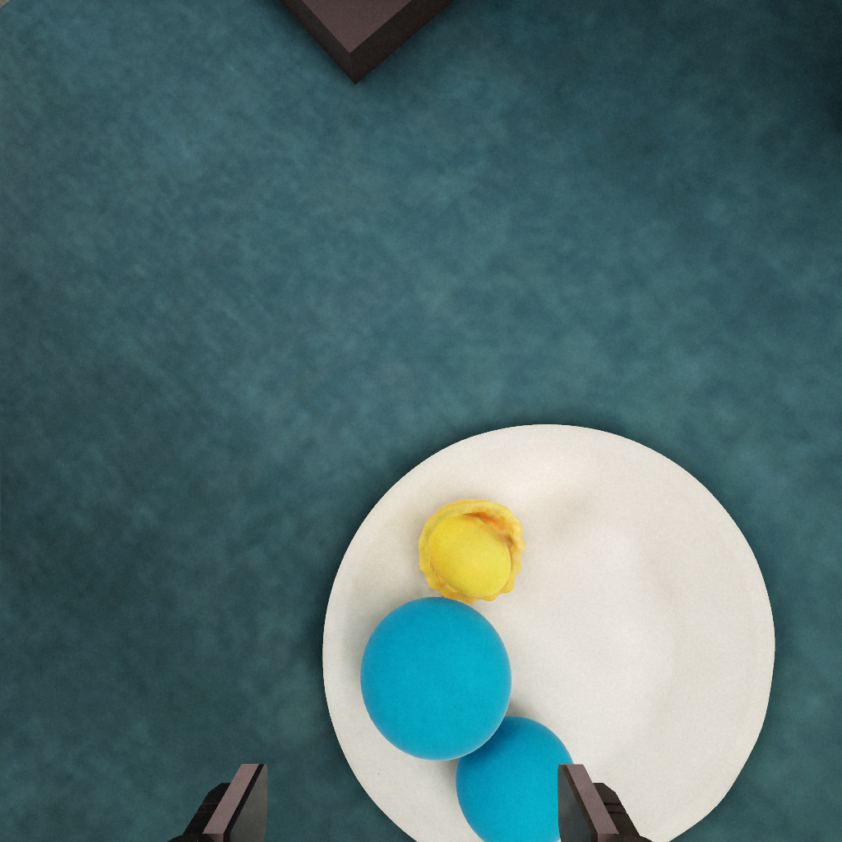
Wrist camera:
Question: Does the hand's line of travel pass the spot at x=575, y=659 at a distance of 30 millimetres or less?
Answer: No

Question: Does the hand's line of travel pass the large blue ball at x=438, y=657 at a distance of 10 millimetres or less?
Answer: No

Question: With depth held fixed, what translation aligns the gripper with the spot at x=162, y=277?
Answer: 120 millimetres left, 183 millimetres up

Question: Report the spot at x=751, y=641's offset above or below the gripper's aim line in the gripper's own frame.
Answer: 17 millimetres up

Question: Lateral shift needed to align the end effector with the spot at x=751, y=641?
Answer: 147 millimetres right

